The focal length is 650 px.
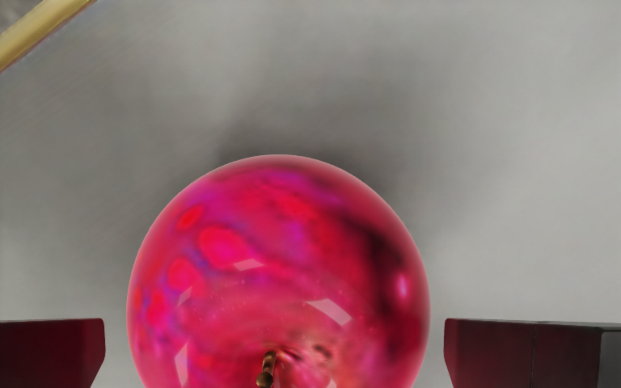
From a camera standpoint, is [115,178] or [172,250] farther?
[115,178]

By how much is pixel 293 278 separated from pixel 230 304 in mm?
15

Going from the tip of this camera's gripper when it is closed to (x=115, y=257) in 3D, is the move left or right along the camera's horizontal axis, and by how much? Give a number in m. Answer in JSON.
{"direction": "left", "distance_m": 0.057}

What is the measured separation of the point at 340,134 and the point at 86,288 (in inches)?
4.14

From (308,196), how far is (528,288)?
106mm

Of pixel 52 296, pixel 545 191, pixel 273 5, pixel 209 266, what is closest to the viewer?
pixel 209 266

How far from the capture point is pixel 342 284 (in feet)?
0.481

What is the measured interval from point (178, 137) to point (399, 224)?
0.254 ft

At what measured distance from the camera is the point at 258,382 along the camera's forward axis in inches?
5.63

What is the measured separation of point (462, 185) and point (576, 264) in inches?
1.97

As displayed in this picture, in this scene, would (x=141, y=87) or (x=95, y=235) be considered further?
(x=95, y=235)

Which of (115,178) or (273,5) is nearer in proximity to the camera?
(273,5)

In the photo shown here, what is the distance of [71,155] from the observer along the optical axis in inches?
8.19

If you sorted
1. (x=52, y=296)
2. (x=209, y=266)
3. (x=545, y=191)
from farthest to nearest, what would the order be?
1. (x=52, y=296)
2. (x=545, y=191)
3. (x=209, y=266)

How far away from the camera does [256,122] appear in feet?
0.661

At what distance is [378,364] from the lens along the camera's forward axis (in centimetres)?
15.3

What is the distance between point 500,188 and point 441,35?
0.053 meters

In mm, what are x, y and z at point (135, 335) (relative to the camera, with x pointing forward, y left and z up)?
(159, 43, -35)

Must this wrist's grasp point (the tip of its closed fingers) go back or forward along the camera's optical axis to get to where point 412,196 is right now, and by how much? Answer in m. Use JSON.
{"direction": "forward", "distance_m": 0.044}

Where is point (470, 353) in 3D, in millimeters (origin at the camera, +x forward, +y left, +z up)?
(143, -35, -35)

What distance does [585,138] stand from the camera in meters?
0.201

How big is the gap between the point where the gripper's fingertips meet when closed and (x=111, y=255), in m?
0.083

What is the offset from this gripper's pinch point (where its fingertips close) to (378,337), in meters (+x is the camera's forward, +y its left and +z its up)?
(-0.016, -0.025, 0.002)

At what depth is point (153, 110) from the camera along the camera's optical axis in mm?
201

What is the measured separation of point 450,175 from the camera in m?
0.207

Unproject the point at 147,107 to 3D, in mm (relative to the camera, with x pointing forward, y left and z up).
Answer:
(200, 50, 27)

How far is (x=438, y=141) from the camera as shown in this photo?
0.202m
